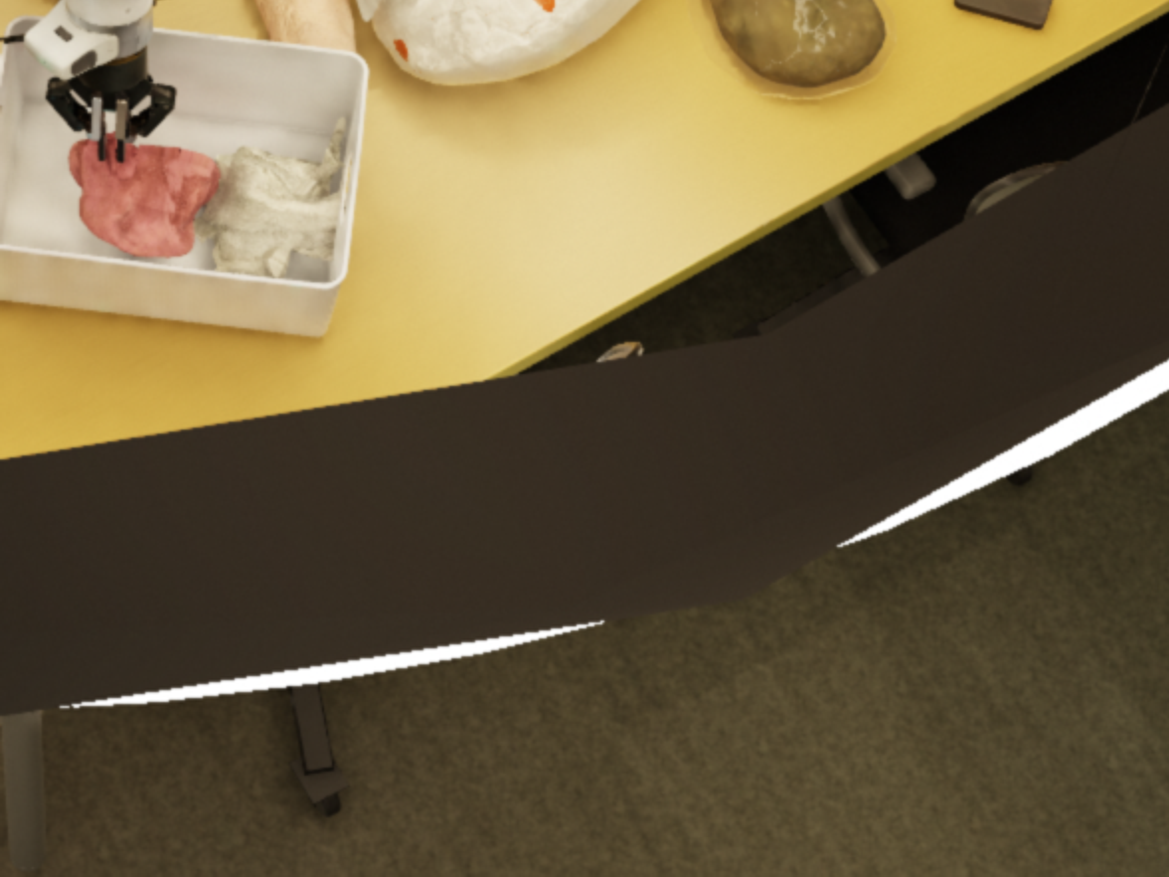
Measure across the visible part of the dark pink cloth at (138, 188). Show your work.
Physical span ≈ 11.8 cm
Endpoints: (123, 252), (149, 145)
Span in pixels = √((149 − 123)² + (252 − 145)²) = 110 px
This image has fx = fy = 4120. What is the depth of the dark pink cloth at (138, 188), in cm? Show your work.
Distance = focal length × physical span ÷ span in pixels = 4120 × 11.8 ÷ 110 = 442.0 cm
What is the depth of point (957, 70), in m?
4.626
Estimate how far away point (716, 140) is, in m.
4.542
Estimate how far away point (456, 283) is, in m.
4.418
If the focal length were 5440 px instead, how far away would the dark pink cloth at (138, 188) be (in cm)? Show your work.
Distance = focal length × physical span ÷ span in pixels = 5440 × 11.8 ÷ 110 = 583.6 cm
